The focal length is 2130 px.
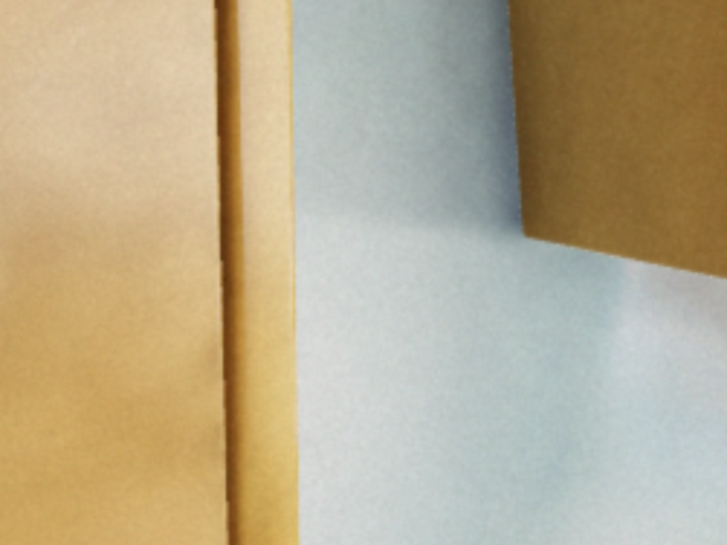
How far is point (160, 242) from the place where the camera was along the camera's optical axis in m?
0.163

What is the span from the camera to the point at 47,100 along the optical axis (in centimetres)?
15.3

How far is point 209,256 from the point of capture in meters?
0.167

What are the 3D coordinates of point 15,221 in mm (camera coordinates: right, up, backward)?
(-25, 4, -153)

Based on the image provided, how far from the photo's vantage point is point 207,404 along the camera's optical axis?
169mm

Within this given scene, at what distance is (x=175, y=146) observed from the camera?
0.532ft

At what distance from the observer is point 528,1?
311 mm

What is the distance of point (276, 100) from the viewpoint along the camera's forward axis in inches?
6.63

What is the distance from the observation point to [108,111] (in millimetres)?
157

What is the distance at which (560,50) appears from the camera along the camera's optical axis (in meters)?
0.309

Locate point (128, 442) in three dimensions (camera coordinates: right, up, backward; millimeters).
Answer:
(-18, -13, -164)
